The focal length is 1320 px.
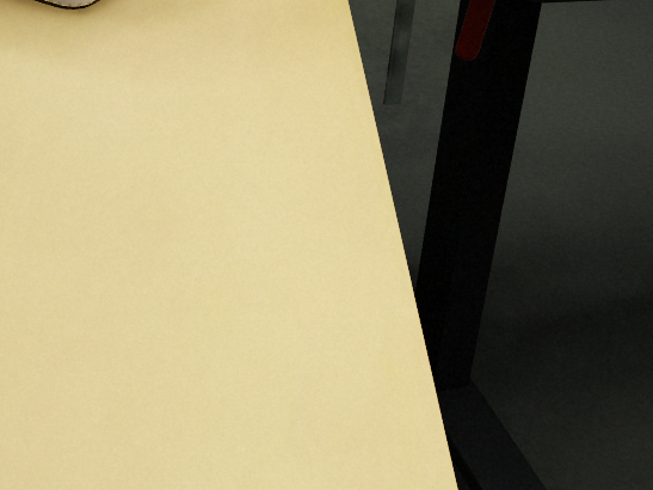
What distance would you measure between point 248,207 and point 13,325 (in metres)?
0.142

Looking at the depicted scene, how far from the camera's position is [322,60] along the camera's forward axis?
31.38 inches

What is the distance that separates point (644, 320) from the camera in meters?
1.880

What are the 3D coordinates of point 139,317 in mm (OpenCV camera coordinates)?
(-81, 31, 577)

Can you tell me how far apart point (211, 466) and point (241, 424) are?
2.7 centimetres

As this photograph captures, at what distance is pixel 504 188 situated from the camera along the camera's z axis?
1.420 m

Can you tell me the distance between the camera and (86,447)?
508 mm

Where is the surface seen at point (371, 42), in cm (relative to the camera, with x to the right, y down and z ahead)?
(8.8, -39.0, 255.4)

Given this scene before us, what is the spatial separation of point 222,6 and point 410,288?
310mm

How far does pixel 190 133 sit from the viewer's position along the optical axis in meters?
0.712

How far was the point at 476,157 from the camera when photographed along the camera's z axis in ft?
4.534

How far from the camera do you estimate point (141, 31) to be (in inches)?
31.79

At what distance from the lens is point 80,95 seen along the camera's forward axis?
736 mm

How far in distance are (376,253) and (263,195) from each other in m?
0.072

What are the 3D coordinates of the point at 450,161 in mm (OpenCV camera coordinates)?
(135, -90, 1433)

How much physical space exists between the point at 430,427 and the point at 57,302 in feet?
0.567

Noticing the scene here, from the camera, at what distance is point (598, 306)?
1.900 metres
